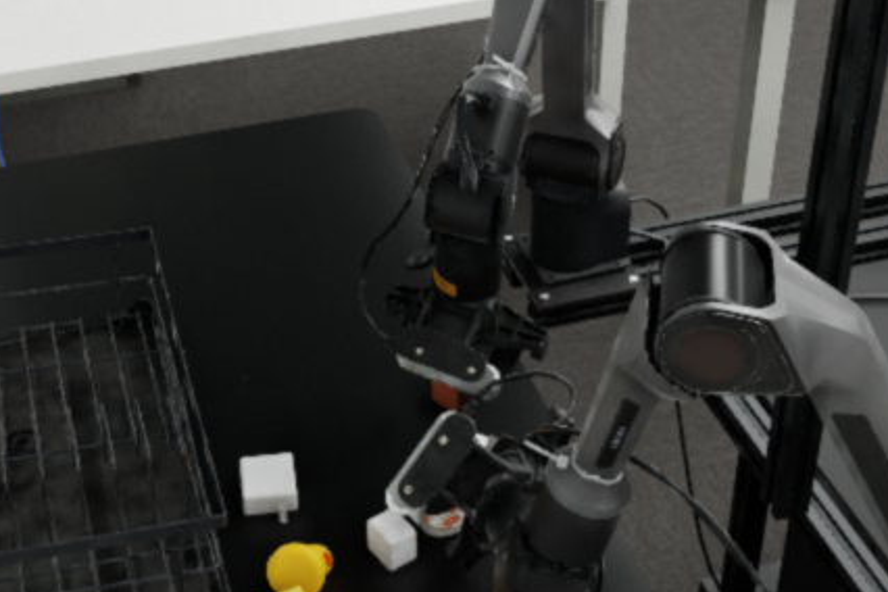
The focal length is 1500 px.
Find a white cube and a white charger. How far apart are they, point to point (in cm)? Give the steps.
White cube: pixel (386, 528), depth ≈ 123.5 cm
White charger: pixel (267, 472), depth ≈ 131.1 cm
Offset in the image plane ≈ 10.7 cm
Depth offset = 131.1 − 123.5 = 7.6 cm
Distance = √(offset in the image plane² + depth offset²) = √(10.7² + 7.6²) = 13.1 cm
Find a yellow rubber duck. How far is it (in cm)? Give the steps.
Position in the image: (307, 563)
Edge pixels: (269, 562), (327, 575)
Size in pixels = √((327 − 269)² + (575 − 562)²) = 59 px
Real size ≈ 4.8 cm
Depth = focal length × real size ÷ size in pixels = 1500 × 4.8 ÷ 59 = 122.0 cm
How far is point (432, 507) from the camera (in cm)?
130.0
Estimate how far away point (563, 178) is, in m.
1.437
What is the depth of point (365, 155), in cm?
178.6
